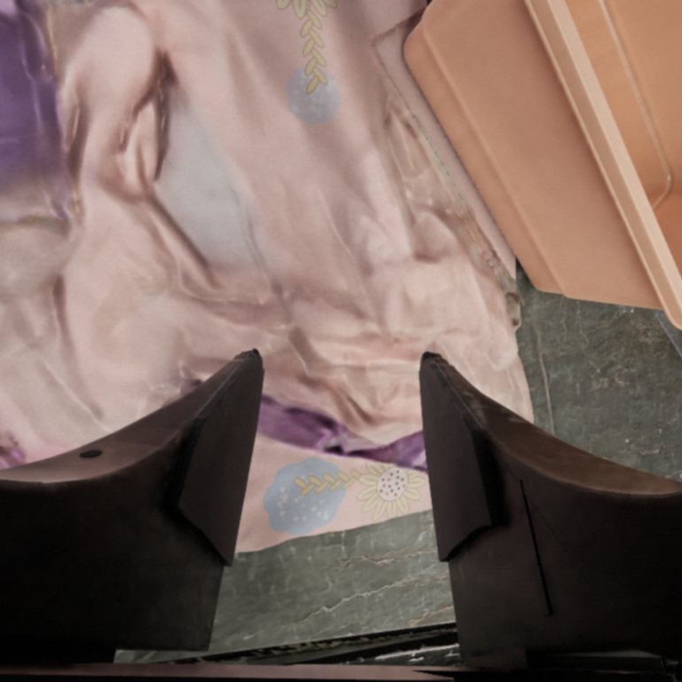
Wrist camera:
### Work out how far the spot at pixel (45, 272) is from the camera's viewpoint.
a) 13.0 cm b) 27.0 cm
b

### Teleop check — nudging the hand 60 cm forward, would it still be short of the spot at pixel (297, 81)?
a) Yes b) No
b

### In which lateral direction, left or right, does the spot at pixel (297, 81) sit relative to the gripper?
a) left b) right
a

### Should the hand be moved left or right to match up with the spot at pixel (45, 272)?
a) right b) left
b

